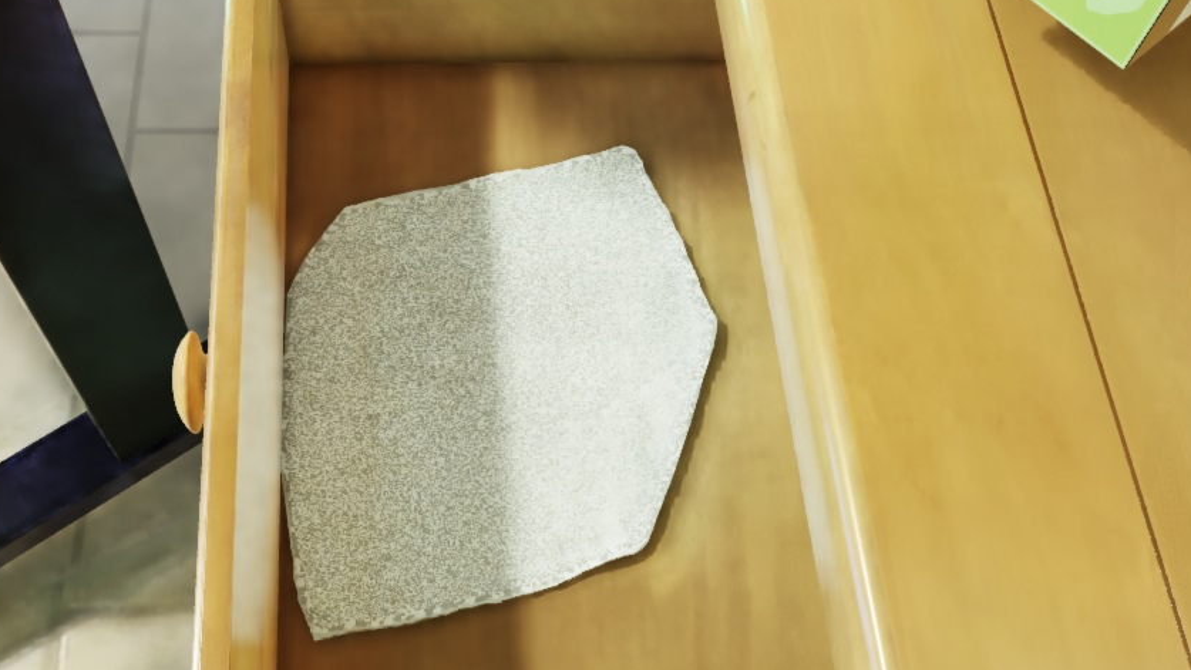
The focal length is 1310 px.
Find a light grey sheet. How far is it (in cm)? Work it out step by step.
Position in the image: (461, 411)
Edges: (282, 435), (714, 341)
Size in the image = √((714 - 282)² + (435 - 341)²) = 442 px
Real size ≈ 22.2 cm
Depth = focal length × real size / size in the image = 1310 × 22.2 / 442 = 65.8 cm
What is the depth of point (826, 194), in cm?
41.9
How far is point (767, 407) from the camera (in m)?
0.67
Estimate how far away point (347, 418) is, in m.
0.64
